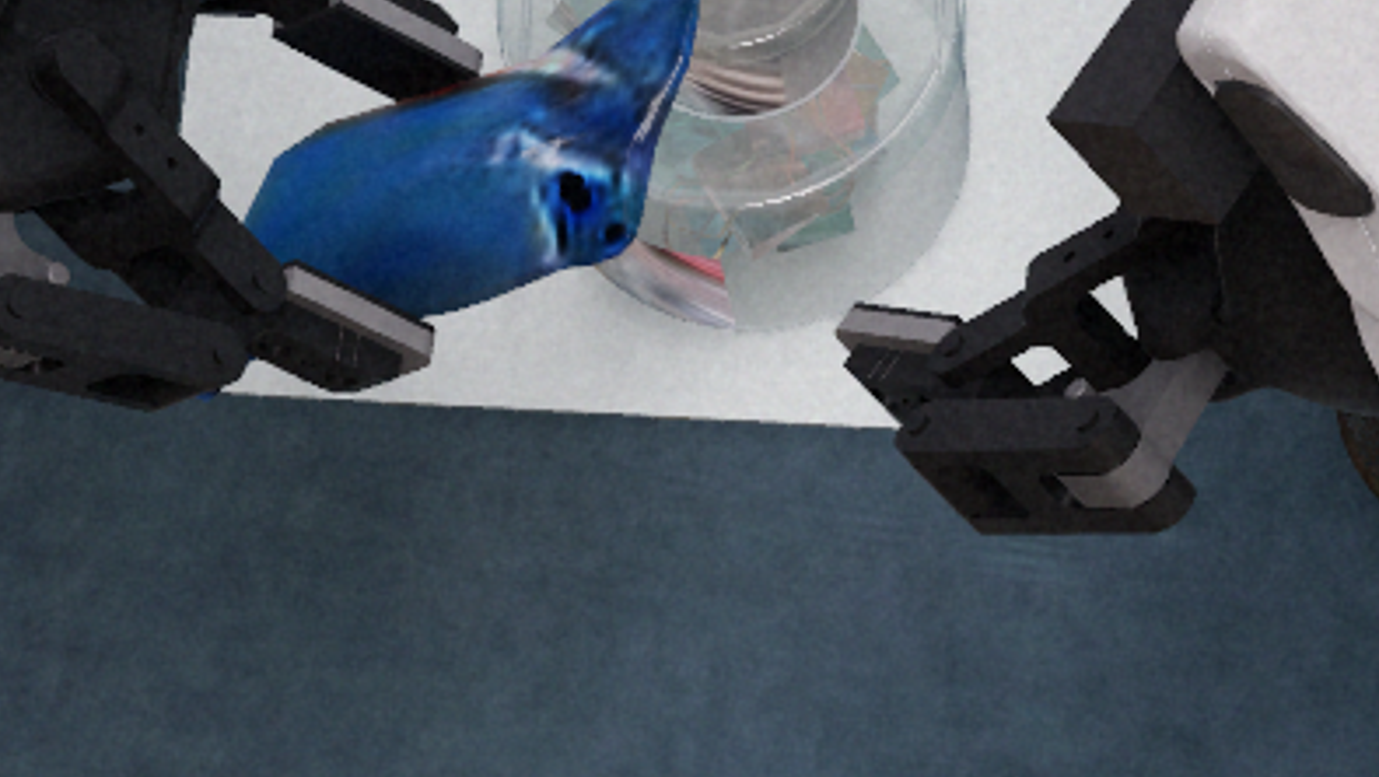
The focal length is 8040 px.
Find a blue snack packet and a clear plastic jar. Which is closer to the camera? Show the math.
Blue snack packet: at (467, 222), depth ≈ 153.2 cm
Clear plastic jar: at (775, 274), depth ≈ 178.3 cm
Compare the depths: 153.2 < 178.3
Answer: blue snack packet
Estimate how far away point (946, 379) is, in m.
1.470
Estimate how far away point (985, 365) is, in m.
1.467
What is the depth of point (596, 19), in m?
1.540
